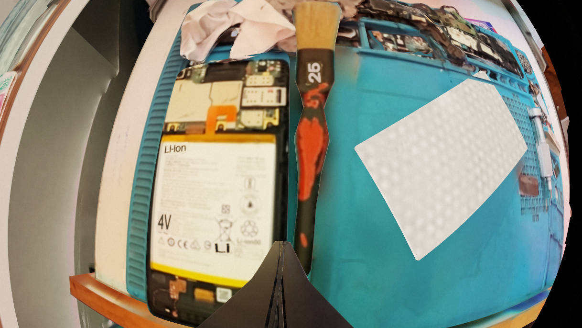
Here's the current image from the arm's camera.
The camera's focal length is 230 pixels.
<question>Could you estimate how far the paintbrush at (315, 47) is from the fingertips of the gripper (centimetres)?</question>
<answer>13.8</answer>
<question>Could you estimate how far the white bubble wrap sheet at (429, 181) is from the fingertips of the gripper (centimetres)?</question>
<answer>11.5</answer>
<question>Could you estimate how far the pale pink cloth at (247, 16) is from the fingertips of the gripper (centimetres)?</question>
<answer>18.9</answer>
<question>Could you estimate how far the dark circuit board at (385, 11) is from the fingertips of the gripper (centimetres)?</question>
<answer>22.5</answer>
